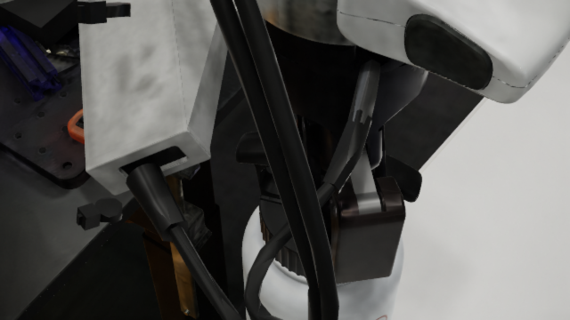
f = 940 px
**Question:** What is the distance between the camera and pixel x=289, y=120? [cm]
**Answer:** 20.4

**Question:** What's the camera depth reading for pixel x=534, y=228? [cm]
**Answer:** 78.9

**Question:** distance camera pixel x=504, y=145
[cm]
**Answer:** 84.3

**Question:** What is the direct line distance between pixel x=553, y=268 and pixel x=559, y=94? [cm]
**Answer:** 19.3

